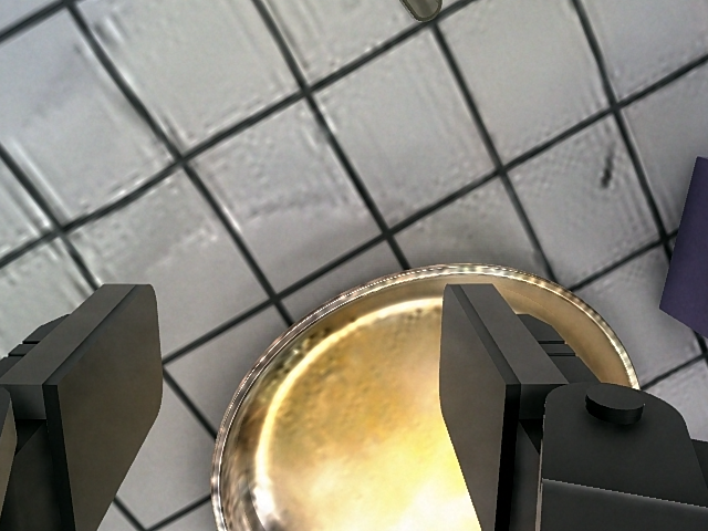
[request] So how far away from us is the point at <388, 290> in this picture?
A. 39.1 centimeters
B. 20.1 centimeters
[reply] B. 20.1 centimeters
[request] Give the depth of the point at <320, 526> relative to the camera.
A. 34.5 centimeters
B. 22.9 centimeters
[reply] B. 22.9 centimeters
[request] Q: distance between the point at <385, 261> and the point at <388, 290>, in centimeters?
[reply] 0.9 centimeters
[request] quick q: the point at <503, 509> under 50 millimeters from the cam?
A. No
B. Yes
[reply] A. No
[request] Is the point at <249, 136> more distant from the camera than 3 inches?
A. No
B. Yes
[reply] B. Yes
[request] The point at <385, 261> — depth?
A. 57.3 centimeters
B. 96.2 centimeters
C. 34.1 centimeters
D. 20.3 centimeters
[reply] D. 20.3 centimeters
